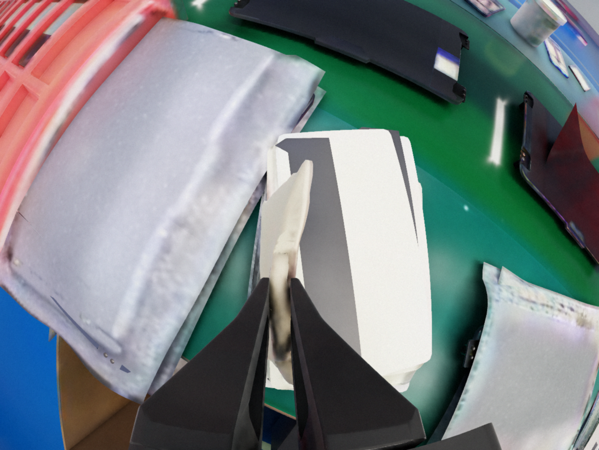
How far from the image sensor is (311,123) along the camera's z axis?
0.920 feet

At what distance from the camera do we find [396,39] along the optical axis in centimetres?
29.0

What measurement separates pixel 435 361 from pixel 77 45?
59.6 centimetres

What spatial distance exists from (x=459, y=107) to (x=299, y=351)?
37.9 centimetres

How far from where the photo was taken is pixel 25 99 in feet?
0.659

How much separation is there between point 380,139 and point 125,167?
0.248 metres

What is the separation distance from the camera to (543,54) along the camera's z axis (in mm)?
381

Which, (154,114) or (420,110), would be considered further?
(420,110)

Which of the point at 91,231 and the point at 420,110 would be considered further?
the point at 420,110

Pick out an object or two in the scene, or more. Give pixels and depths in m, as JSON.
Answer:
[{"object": "dark panel", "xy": [541, 136], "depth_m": 0.286}]

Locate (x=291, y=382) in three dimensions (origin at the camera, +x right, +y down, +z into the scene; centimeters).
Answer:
(-0.4, 7.4, 11.3)

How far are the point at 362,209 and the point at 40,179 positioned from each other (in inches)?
13.84

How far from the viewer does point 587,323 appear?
22.7cm

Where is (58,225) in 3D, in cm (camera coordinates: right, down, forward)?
(-25.4, 0.0, 20.6)

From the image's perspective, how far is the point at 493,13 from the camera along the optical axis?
0.371 metres

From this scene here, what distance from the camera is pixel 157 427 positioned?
3.3cm

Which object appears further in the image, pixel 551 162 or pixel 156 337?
pixel 551 162

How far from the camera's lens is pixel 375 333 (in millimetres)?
200
